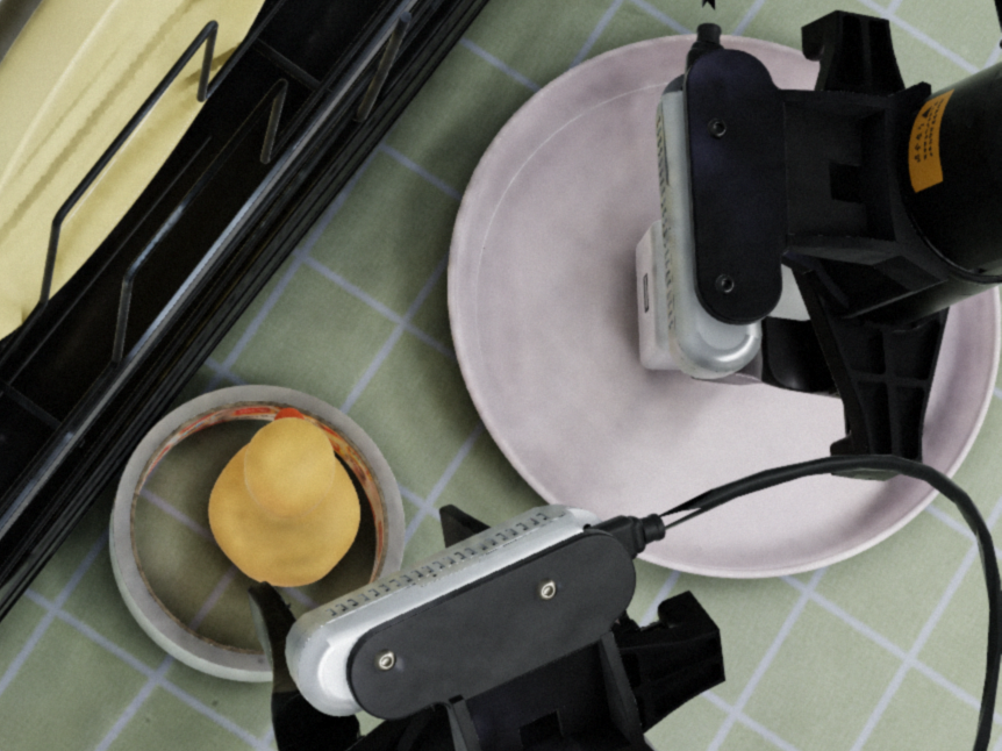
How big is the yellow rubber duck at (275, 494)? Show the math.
Actual size ~ 4.7 cm
Edges: (235, 454), (340, 559)
Size in the image = sqrt((340 - 235)**2 + (559 - 454)**2) = 148 px
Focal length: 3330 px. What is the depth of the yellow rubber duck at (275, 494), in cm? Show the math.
Distance from the camera = focal length * actual size / size in the image = 3330 * 4.7 / 148 = 105.8 cm
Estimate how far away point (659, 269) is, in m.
1.066
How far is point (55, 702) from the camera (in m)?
1.029
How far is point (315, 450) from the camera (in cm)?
102.2
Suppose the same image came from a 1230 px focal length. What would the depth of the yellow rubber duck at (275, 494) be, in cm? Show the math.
Distance from the camera = focal length * actual size / size in the image = 1230 * 4.7 / 148 = 39.1 cm
